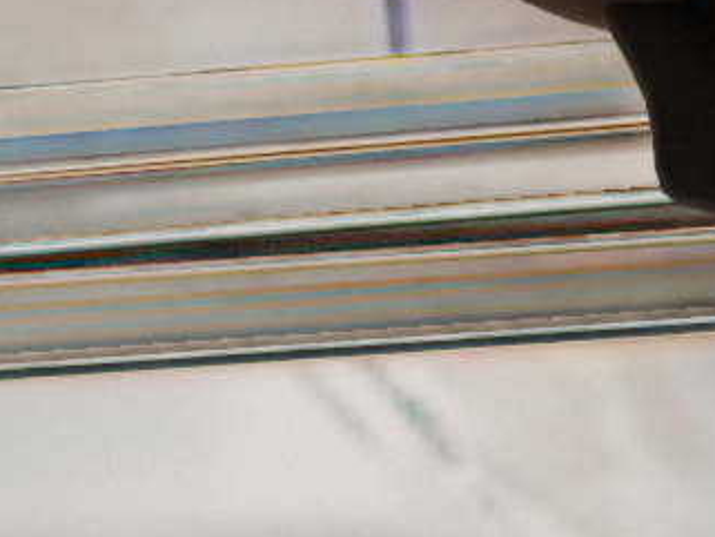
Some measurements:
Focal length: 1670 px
Q: How far is the spot at (375, 368) from where the picture was taken?
A) 4cm
B) 14cm
C) 7cm
D) 27cm
A: D
Q: What's the camera's distance to the spot at (482, 188)?
A) 65cm
B) 30cm
C) 7cm
D) 14cm
A: B
Q: Compute the norm of the vector from the spot at (319, 433) to the spot at (468, 342).
A) 2cm
B) 4cm
A: B
Q: What's the distance to the spot at (148, 357) from the camera position?
A) 45cm
B) 29cm
A: B
Q: How far from the spot at (482, 188) is the spot at (248, 134)?
A) 4cm
B) 2cm
A: A
Q: I wonder if the spot at (564, 1) is further away from the camera than the spot at (248, 134).
A) Yes
B) No
A: B
